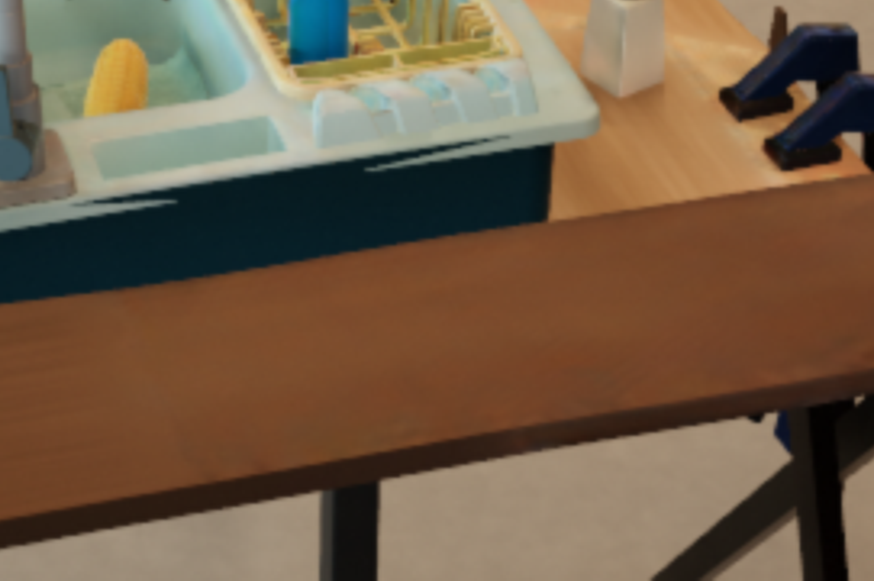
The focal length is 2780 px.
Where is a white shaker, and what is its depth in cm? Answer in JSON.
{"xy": [611, 37], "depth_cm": 154.6}
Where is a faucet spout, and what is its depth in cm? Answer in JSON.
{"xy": [4, 159], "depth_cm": 129.1}
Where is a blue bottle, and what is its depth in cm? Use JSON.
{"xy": [317, 20], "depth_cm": 141.7}
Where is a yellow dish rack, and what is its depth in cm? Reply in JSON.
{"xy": [411, 59], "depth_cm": 142.9}
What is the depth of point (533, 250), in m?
1.260
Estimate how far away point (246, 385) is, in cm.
117.2
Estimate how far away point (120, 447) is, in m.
1.137
